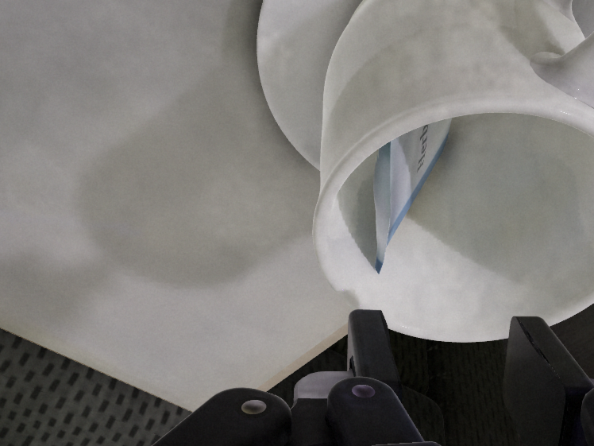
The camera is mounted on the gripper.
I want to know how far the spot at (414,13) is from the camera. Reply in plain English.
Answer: Estimated at 8.1 inches.
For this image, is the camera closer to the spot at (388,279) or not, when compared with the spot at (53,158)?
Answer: yes
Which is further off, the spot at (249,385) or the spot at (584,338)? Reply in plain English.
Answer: The spot at (584,338) sits farther back.
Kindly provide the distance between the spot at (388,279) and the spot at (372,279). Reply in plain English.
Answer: They're about 0.3 inches apart.
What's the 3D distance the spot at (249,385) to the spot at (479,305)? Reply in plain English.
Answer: Straight line: 9.2 inches.
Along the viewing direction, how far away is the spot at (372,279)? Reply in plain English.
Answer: The camera is 8.9 inches from the spot at (372,279).
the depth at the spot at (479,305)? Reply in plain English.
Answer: About 9.0 inches from the camera.
